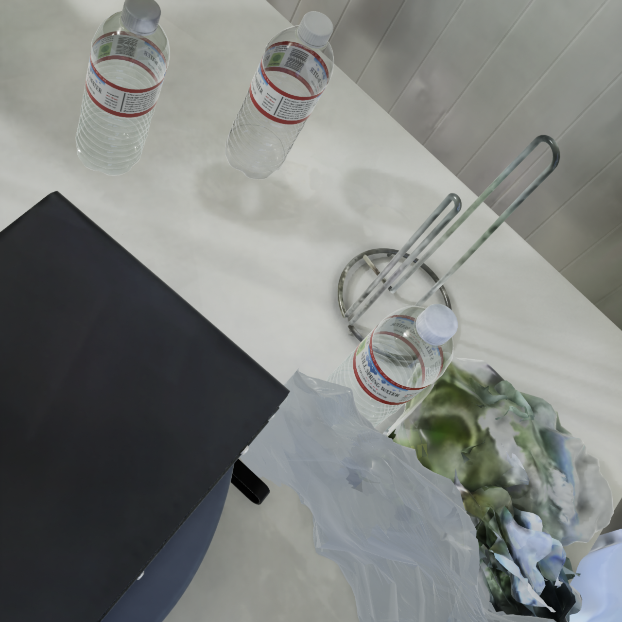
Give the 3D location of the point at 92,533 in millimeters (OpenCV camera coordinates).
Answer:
(-122, 124, 484)

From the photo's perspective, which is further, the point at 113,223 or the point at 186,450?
the point at 113,223

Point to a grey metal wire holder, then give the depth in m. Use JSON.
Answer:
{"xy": [537, 182], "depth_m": 0.654}

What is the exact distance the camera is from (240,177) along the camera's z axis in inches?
34.51

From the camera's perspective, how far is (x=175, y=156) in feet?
2.823

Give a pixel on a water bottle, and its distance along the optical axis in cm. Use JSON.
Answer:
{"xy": [284, 82], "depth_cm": 75.2}

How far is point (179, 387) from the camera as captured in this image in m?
0.538

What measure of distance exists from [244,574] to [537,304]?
1.438 feet

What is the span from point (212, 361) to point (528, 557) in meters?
0.299

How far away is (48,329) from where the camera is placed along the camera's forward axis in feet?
1.724

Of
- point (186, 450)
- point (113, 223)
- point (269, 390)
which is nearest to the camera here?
point (186, 450)

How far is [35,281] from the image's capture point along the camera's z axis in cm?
53.6

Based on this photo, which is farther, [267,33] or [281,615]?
[267,33]

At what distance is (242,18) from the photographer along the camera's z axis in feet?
3.184

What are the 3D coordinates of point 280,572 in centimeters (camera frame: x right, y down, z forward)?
(-2.5, 21.7, 71.9)

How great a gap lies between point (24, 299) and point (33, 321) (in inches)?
0.61

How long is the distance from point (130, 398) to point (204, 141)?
422 millimetres

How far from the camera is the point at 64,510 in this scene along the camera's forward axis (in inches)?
19.07

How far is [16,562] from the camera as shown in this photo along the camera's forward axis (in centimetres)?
46.5
